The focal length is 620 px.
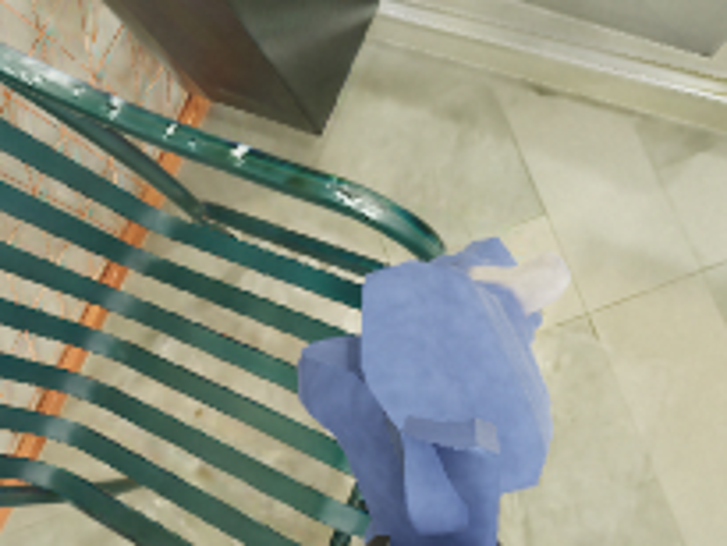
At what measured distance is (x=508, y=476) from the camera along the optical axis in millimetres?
97

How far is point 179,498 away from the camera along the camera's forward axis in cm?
75.1

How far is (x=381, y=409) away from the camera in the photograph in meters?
0.10

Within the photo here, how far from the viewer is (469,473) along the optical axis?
0.09m

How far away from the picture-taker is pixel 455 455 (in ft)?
0.29

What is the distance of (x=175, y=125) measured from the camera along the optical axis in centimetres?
66.2

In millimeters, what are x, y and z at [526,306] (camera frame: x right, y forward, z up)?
(43, 154, -11)

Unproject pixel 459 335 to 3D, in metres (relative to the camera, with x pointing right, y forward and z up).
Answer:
(0.018, 0.110, -0.013)

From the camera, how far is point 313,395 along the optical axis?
4.41 inches

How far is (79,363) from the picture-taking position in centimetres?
131.5

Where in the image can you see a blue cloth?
(455, 437)
